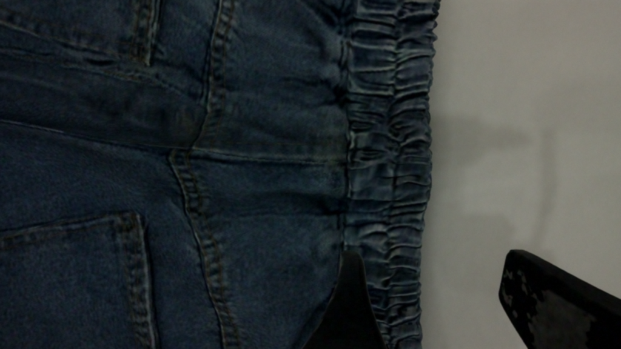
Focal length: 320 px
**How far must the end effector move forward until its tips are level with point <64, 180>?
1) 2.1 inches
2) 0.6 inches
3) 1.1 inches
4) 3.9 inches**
1

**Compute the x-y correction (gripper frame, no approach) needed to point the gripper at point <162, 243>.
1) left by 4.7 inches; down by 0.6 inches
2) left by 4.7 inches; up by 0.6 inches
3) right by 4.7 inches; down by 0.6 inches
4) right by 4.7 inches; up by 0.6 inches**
1

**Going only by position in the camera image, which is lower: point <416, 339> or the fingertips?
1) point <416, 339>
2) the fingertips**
1

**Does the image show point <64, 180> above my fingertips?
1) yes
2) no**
1

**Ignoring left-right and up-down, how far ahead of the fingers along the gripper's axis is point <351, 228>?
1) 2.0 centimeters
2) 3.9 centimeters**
2

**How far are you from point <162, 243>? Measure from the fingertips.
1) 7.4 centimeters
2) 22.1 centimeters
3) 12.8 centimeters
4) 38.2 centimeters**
3

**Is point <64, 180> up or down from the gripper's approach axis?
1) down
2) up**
2

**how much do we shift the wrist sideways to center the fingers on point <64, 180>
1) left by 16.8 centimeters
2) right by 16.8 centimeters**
1

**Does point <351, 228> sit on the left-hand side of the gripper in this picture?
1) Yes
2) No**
1

